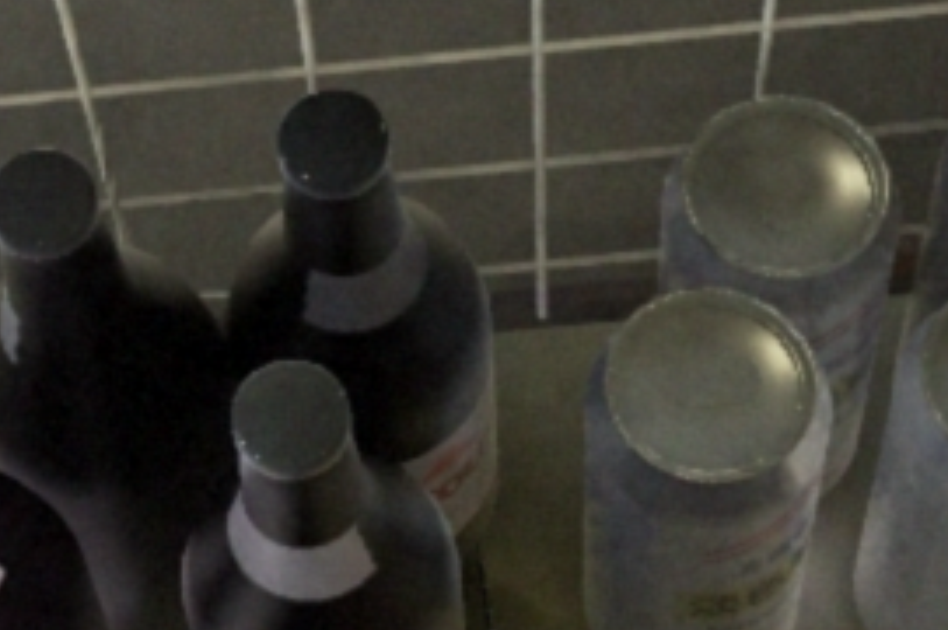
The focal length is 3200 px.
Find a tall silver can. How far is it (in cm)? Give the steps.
Pixel: (708, 558)
Edges: (585, 491), (817, 491)
Apparent span = 817 - 585 = 232 px
Physical span ≈ 6.2 cm
Distance = focal length * physical span / apparent span = 3200 * 6.2 / 232 = 85.5 cm
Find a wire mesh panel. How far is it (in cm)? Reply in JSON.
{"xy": [89, 106], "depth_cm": 87.3}
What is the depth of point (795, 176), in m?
0.843
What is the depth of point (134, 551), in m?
0.896
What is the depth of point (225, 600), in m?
0.817
